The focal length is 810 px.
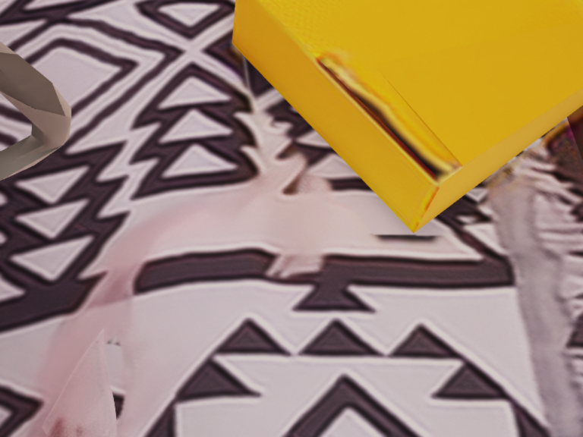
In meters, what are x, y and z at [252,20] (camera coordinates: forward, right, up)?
(0.476, -0.023, 0.116)

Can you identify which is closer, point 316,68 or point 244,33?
point 316,68

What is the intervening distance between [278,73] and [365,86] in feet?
0.234

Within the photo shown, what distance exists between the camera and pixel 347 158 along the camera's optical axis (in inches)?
18.82

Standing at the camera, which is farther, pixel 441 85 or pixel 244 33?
pixel 244 33

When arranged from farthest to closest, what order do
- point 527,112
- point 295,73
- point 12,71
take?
1. point 295,73
2. point 527,112
3. point 12,71

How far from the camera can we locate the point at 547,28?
1.558 feet

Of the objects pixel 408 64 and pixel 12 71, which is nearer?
pixel 12 71

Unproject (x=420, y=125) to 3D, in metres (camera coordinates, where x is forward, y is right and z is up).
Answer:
(0.429, 0.068, 0.049)

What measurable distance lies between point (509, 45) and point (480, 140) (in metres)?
0.074

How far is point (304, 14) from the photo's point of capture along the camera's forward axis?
456mm

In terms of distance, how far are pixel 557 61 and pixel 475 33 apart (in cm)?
4.9

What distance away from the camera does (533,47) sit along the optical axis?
46.6 centimetres

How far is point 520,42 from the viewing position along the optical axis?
1.531 feet

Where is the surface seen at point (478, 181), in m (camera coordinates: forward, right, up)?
(0.480, 0.111, 0.022)

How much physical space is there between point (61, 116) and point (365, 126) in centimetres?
38.6

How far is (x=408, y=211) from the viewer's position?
17.98 inches

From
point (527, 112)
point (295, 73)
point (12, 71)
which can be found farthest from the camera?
point (295, 73)

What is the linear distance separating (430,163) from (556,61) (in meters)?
0.109

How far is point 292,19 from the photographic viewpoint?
453mm

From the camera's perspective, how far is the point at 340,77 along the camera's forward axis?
43.8cm

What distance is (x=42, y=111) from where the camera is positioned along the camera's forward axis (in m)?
0.060

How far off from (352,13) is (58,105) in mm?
418
